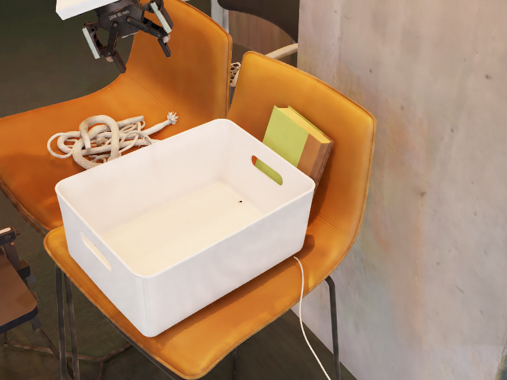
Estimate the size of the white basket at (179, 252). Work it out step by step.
True size: about 41.3 cm
Edges: (85, 271), (281, 156)
Size in the image = sqrt((281 - 85)^2 + (271 - 156)^2) = 227 px
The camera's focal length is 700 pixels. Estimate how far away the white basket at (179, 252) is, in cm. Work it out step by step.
Depth = focal length * true size / size in the image = 700 * 41.3 / 227 = 127.4 cm
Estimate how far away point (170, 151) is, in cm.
136.8
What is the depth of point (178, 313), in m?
1.165
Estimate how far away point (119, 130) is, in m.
1.688
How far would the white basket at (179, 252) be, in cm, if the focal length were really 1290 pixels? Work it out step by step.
Depth = focal length * true size / size in the image = 1290 * 41.3 / 227 = 234.7 cm
